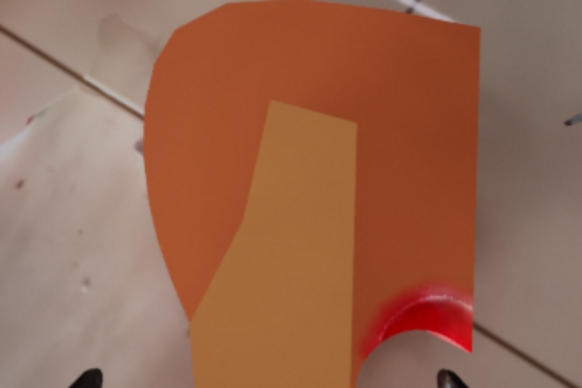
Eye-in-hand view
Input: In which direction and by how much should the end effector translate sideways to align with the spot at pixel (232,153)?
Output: Compared with the fingertips, the spot at pixel (232,153) sits off to the side by 21 mm to the left.
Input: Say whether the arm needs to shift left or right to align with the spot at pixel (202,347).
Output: Measured against the claw, the spot at pixel (202,347) lies left.
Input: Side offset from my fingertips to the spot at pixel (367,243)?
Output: I need to move sideways to line up with the spot at pixel (367,243), and the move is 51 mm to the right.
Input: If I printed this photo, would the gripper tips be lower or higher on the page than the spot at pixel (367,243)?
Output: In the photo, the gripper tips appear lower than the spot at pixel (367,243).
